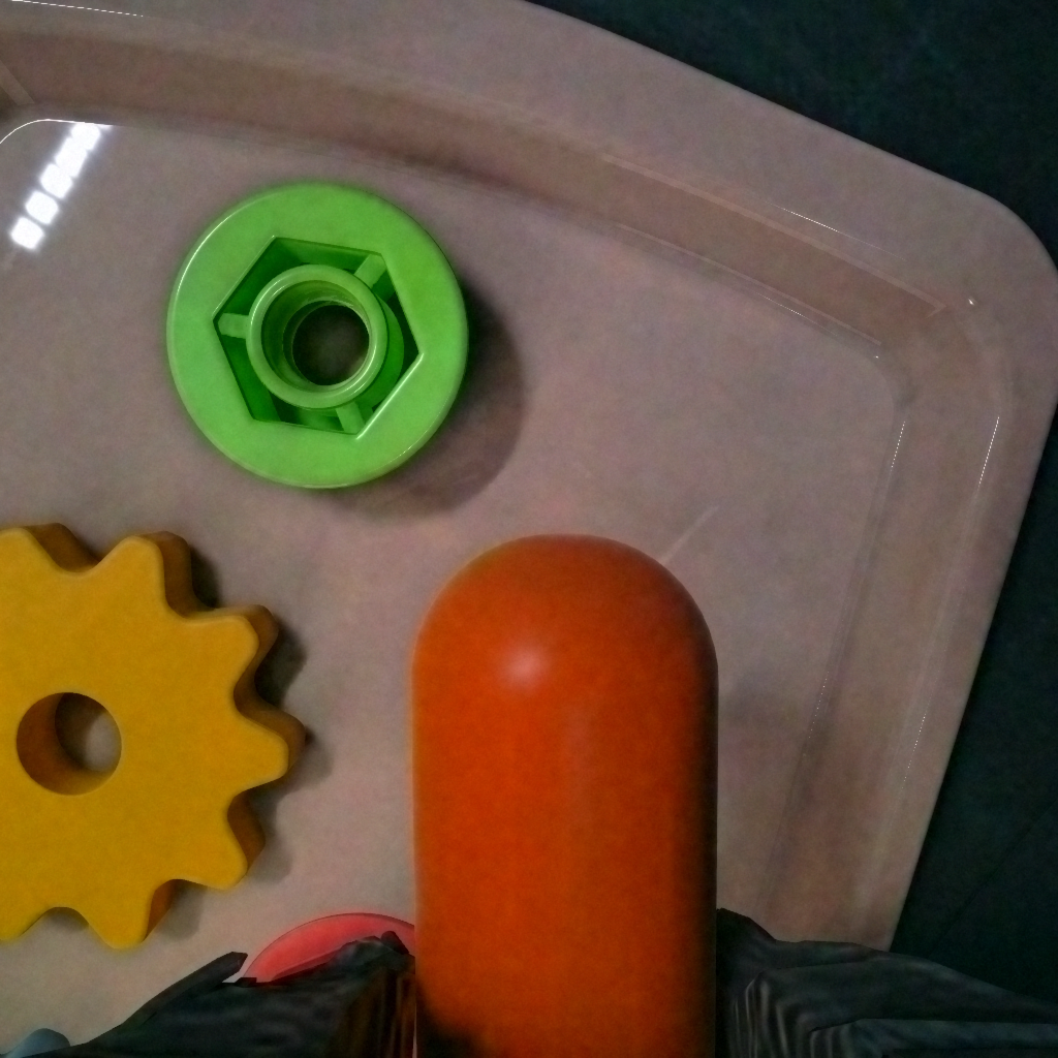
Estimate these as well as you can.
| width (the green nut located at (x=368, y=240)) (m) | 0.034 |
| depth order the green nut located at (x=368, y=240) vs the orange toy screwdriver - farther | green nut |
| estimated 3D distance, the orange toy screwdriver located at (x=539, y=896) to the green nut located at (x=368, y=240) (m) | 0.073 |
